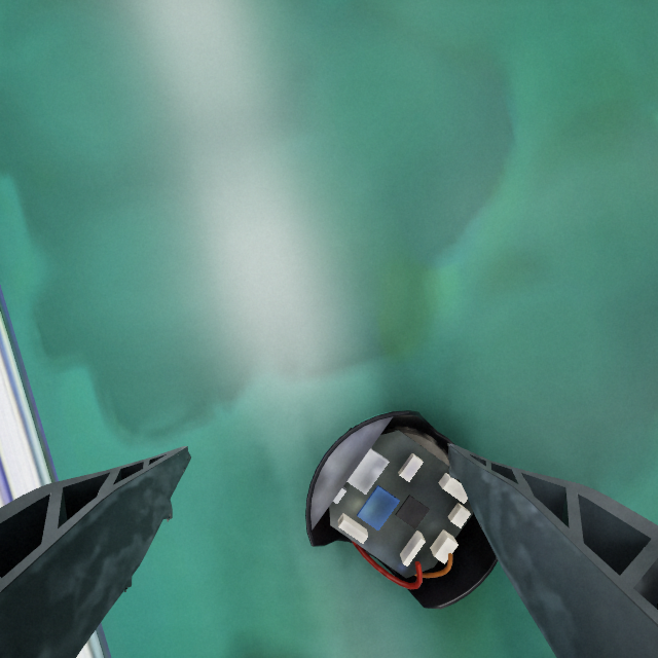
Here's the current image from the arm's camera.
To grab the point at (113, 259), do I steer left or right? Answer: left
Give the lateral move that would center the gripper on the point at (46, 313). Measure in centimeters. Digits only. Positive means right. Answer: -13.2
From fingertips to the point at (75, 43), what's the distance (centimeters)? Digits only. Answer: 22.3
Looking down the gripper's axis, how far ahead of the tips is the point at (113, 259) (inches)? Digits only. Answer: 2.6
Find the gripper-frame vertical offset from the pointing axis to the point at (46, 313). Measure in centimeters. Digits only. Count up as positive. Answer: 4.6
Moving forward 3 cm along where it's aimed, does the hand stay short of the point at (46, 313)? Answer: yes
